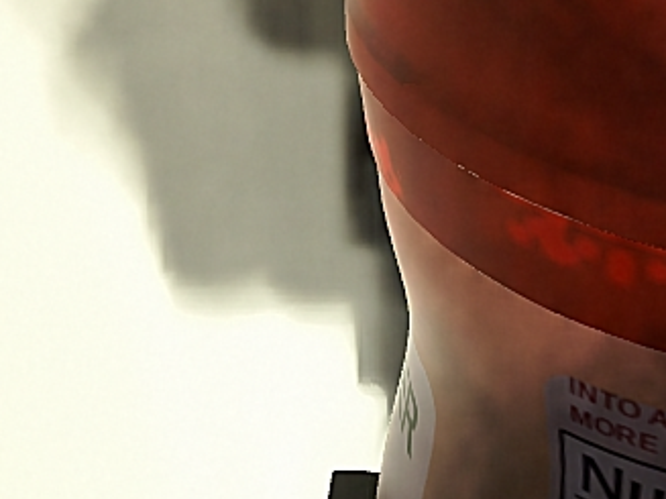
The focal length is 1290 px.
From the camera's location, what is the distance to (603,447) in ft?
0.32

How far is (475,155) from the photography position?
0.287ft

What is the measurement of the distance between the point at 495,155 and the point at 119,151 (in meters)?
0.10

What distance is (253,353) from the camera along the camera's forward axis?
190 mm

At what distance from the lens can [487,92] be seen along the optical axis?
85mm

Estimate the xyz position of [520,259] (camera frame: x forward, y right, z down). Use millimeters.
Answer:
(90, 13, 1)

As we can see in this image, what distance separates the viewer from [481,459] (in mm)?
111

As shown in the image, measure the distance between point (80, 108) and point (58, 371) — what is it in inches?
1.74

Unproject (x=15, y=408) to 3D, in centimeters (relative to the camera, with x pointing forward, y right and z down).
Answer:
(19.8, -4.7, 2.4)

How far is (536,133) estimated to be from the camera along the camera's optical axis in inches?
3.26

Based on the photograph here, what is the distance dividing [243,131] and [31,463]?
6.9 centimetres

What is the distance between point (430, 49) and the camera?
89 millimetres

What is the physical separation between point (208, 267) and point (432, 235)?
0.09m

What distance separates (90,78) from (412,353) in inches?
2.58

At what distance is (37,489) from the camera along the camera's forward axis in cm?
20.7

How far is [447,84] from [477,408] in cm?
3.2

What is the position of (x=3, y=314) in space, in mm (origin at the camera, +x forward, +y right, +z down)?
(188, -47, 9)

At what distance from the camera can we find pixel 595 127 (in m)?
0.08
